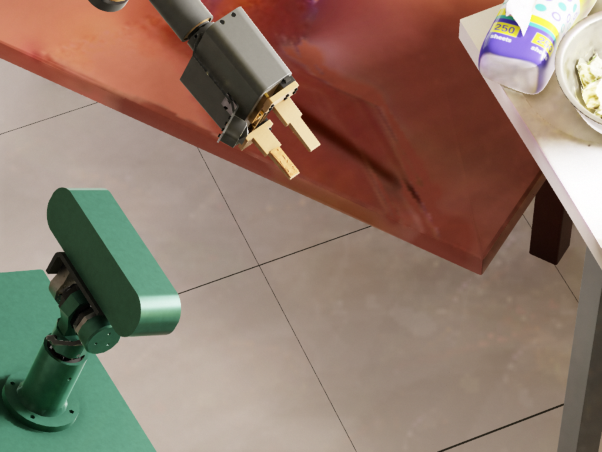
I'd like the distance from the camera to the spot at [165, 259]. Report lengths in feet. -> Approx. 11.2 feet.
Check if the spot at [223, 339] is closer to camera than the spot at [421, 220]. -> No.
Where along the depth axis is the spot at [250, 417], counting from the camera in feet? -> Approx. 10.6 feet.
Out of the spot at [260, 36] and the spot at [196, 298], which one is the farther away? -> The spot at [196, 298].
